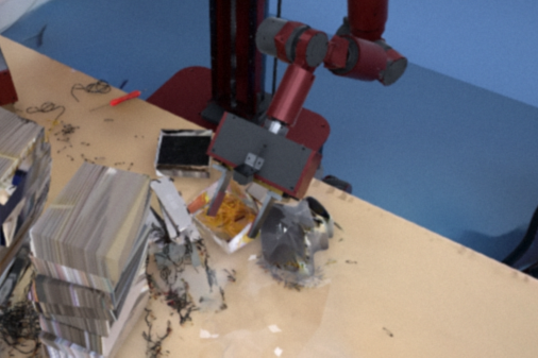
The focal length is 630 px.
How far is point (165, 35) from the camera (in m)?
2.73
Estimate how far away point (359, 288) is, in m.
0.99
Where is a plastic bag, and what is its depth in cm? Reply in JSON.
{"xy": [297, 239], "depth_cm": 101.0}
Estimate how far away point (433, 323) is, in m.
0.95
